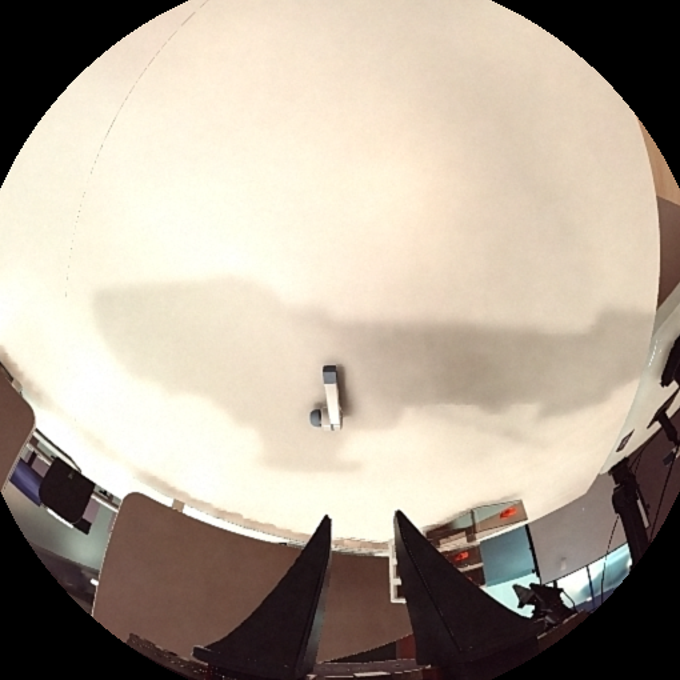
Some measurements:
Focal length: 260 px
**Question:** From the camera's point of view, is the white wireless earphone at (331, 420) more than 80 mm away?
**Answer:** Yep

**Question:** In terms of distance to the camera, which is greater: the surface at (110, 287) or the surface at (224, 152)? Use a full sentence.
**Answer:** Of the pair the surface at (110, 287) and the surface at (224, 152), the one farther out is the surface at (110, 287).

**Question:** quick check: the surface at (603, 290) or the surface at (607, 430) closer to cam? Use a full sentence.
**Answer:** The surface at (603, 290) and the surface at (607, 430) differ in depth, and the closer of them is the surface at (603, 290).

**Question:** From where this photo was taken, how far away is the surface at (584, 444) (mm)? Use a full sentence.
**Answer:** Along the camera's viewing axis, the surface at (584, 444) is 208 mm out.

